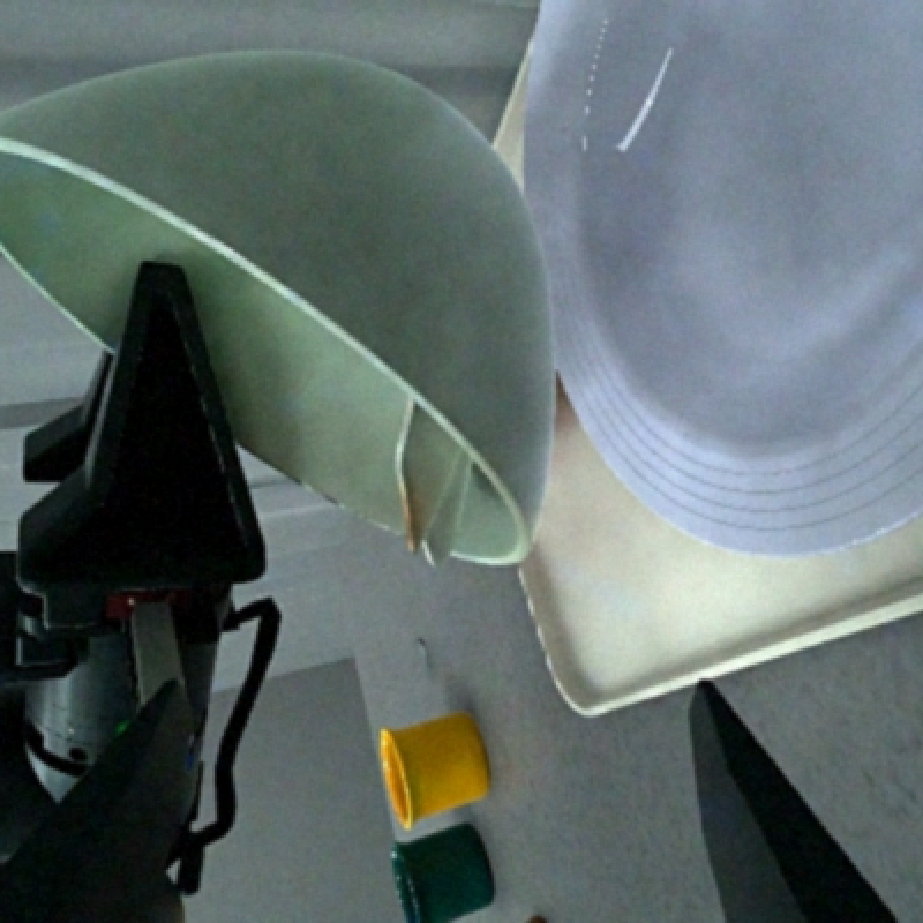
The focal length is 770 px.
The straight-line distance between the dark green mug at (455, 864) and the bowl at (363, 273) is 65 cm.
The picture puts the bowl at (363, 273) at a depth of 11 cm.
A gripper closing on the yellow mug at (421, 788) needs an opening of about 7 cm.
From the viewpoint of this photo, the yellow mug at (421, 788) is 59 cm away.
